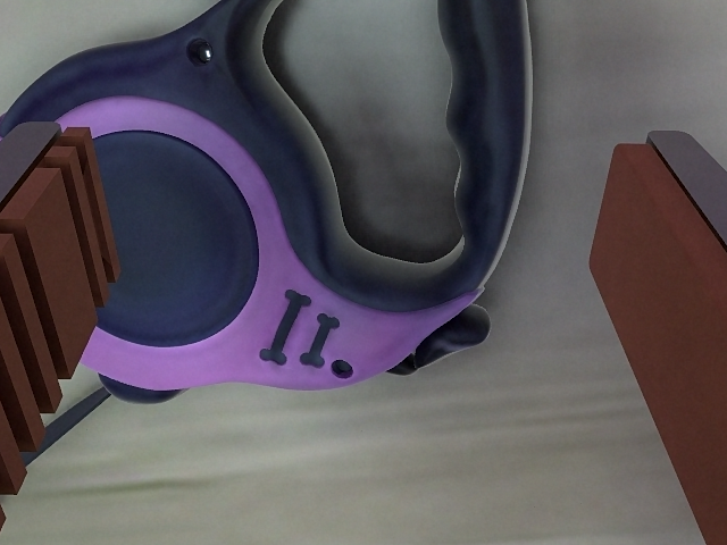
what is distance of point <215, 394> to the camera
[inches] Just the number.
8.1

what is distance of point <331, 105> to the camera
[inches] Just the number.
6.9

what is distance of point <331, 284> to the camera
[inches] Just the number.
6.3

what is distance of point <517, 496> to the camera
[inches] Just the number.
8.1

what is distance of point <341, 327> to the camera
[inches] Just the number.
6.4

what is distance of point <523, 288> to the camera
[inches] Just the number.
7.3

